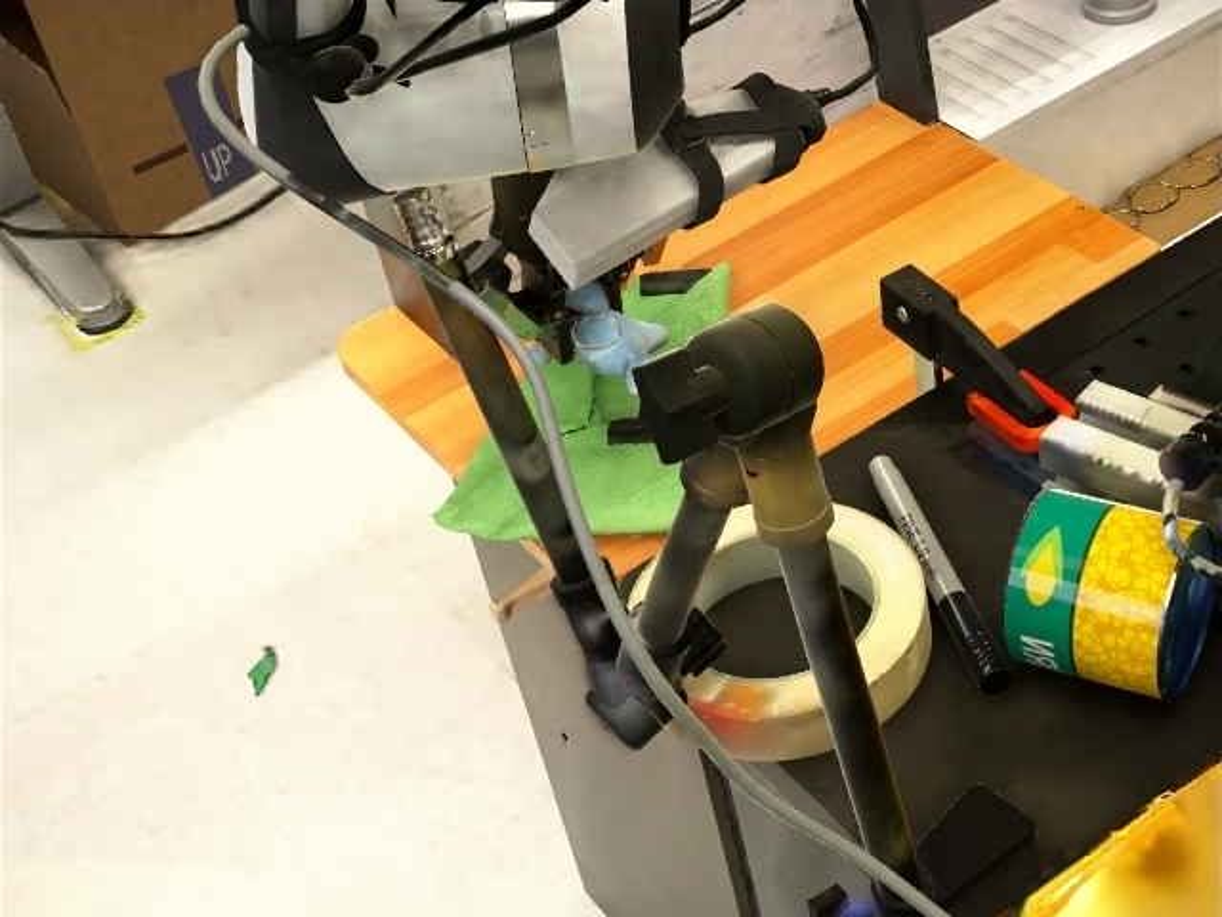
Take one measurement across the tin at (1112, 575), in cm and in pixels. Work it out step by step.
True size ≈ 6.2 cm
Endpoints: (1085, 677), (1132, 506)
Apparent size = √((1132 − 1085)² + (677 − 506)²) = 177 px
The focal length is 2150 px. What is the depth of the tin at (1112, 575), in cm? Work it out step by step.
Distance = focal length × true size / apparent size = 2150 × 6.2 / 177 = 75.3 cm
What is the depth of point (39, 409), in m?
2.309
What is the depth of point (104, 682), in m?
1.963
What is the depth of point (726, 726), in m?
0.773
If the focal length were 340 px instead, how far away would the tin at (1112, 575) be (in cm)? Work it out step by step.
Distance = focal length × true size / apparent size = 340 × 6.2 / 177 = 11.9 cm
